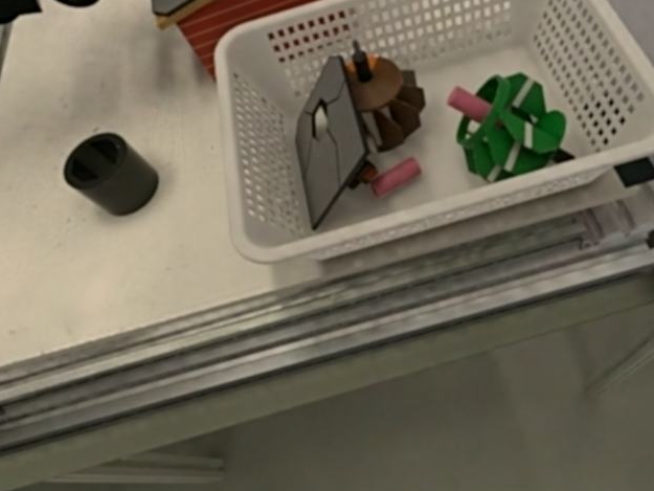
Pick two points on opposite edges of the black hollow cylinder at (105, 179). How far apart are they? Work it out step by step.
True size ≈ 6.9 cm
Opposite edges: (88, 199), (135, 149)
Apparent size = √((135 - 88)² + (199 - 149)²) = 69 px
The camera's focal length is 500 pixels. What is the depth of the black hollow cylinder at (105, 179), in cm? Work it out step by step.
Distance = focal length × true size / apparent size = 500 × 6.9 / 69 = 50.0 cm
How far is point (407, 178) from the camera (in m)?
0.49
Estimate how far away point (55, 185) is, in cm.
58.6
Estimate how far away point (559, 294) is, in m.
0.49
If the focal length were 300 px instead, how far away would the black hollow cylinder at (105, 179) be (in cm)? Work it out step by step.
Distance = focal length × true size / apparent size = 300 × 6.9 / 69 = 30.0 cm
